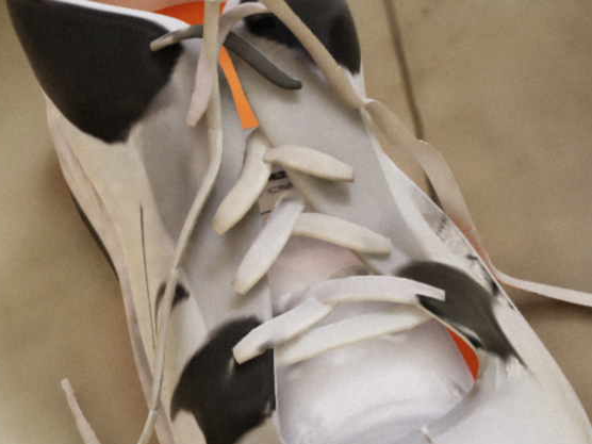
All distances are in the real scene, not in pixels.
Q: Measure the straight-line distance from the spot at pixel (295, 401) to the spot at pixel (423, 358). Use a full sentence.
A: The real-world distance between the spot at pixel (295, 401) and the spot at pixel (423, 358) is approximately 32 millimeters.
Q: From this vantage point, how far off is the spot at pixel (366, 282)? Use a full sentence.
A: The range from the camera to the spot at pixel (366, 282) is 391 millimeters.
Q: Tell me the distance between the camera and the spot at pixel (295, 401). Use a full sentence.
A: The estimated depth of the spot at pixel (295, 401) from the camera is 390 millimeters.
Q: distance from camera to the spot at pixel (424, 125)? Use a full sentence.
A: From the viewpoint of this photo, the spot at pixel (424, 125) is 542 millimeters away.
Q: depth check: the spot at pixel (28, 322) beyond the spot at pixel (283, 36)?
A: yes
Q: From the camera, how far is the spot at pixel (423, 358)? Use a full sentence.
A: The depth at the spot at pixel (423, 358) is 395 millimeters.
